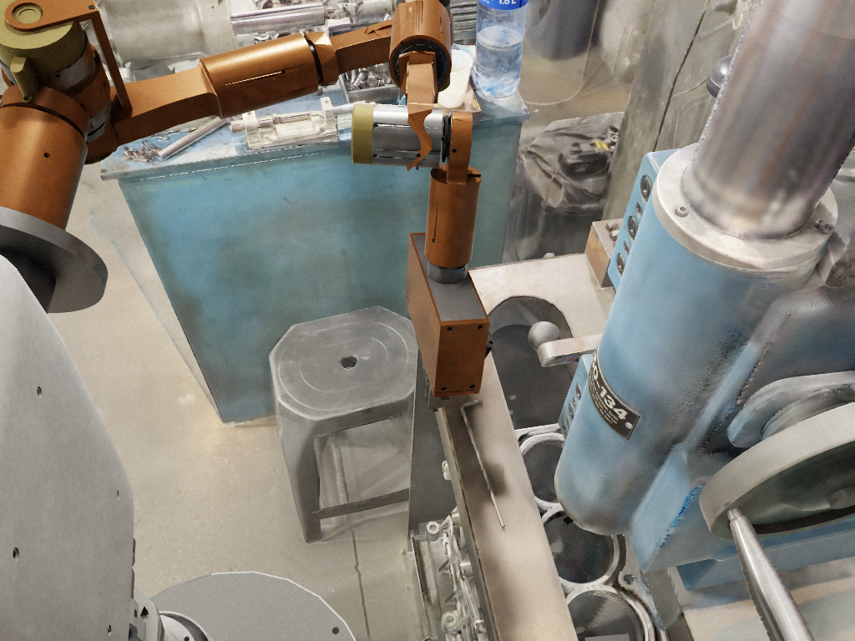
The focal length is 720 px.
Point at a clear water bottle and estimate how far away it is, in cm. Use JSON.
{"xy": [491, 68], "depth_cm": 129.8}
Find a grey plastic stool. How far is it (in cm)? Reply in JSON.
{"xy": [385, 380], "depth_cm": 149.1}
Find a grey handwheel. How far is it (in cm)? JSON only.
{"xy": [812, 459], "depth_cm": 37.9}
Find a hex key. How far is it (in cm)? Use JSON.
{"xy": [469, 431], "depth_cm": 79.6}
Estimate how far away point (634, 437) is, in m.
0.505
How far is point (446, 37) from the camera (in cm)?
68.3
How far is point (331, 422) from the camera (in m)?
1.441
